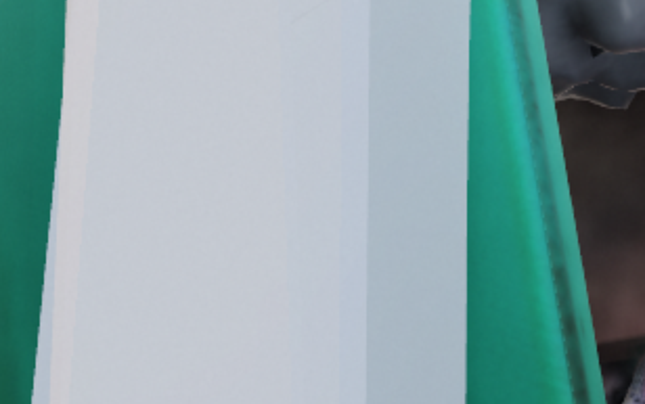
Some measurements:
- How far apart are pixel (627,135) and pixel (9,170) in real space, point to point in cm?
- 84.2 cm
- I'd like the distance from the camera to pixel (520,210). [cm]
- 16.7 cm
- Estimate the camera's range to pixel (627,135). [cm]
- 100.3 cm
- What distance separates pixel (9,170) from the camera in cm?
- 29.9 cm
- Distance of pixel (610,197) from the lens in cm?
- 99.3 cm
- What's the depth to pixel (15,11) in cm?
- 32.6 cm
- For the log: distance between pixel (610,197) and pixel (543,126) in cm?
- 86.3 cm
- Quick check: how far is pixel (61,51) from pixel (15,11) in cm?
- 4.9 cm
